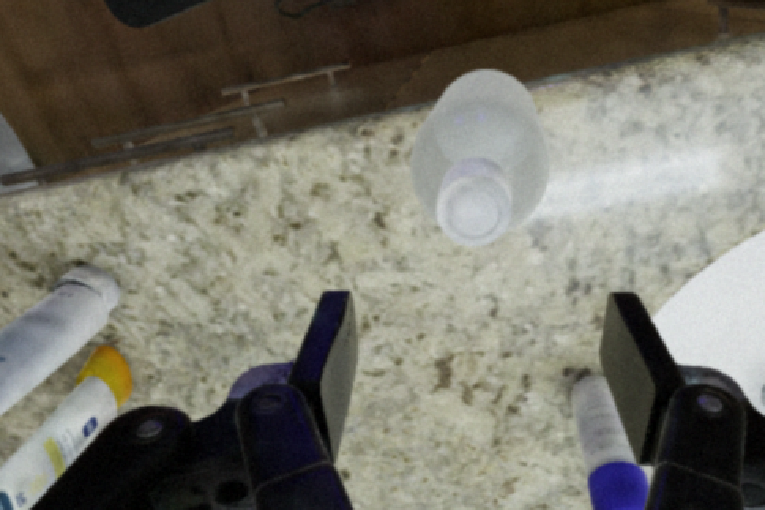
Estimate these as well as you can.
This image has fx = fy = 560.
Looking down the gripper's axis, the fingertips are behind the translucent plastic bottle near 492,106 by 3.8 inches.
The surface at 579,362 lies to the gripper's right.
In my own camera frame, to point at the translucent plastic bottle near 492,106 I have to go up.
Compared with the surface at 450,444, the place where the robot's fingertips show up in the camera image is higher.
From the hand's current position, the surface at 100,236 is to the left.
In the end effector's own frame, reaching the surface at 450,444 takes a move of 0.4 inches to the left, 10.2 inches down and 7.9 inches forward.
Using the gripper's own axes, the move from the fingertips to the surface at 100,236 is 9.8 inches to the left, 3.2 inches down and 8.6 inches forward.
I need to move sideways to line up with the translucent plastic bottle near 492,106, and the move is 0.3 inches to the right.
